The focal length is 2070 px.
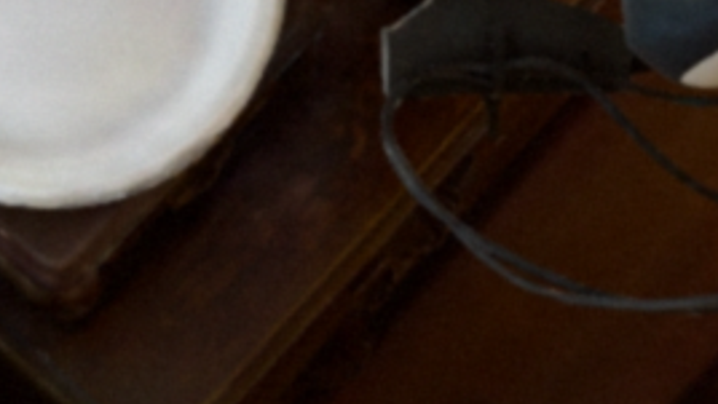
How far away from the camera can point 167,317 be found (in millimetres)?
1242

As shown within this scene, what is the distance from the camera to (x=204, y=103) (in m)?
1.115

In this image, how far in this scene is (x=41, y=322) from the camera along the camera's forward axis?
48.58 inches

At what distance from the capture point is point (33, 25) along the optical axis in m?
1.133

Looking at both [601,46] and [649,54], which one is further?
[601,46]

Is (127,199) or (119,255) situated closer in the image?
(127,199)

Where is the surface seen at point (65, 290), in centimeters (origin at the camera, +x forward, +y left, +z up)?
(112.5, 16.0, -4.8)

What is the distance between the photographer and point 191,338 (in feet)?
4.067

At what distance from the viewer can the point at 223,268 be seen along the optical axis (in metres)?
1.254

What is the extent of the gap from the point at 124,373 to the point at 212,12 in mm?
230

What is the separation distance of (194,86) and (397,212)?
20.1 cm

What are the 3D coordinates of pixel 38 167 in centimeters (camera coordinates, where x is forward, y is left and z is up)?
(109.1, 16.9, 1.8)

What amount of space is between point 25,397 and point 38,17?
0.553 m

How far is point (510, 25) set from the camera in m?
1.109

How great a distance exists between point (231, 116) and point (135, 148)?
0.183 feet

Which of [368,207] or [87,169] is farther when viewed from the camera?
[368,207]

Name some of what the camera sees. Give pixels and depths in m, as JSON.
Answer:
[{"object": "paper plate", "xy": [105, 14], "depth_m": 1.141}]

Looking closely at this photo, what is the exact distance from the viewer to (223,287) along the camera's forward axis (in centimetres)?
125.1
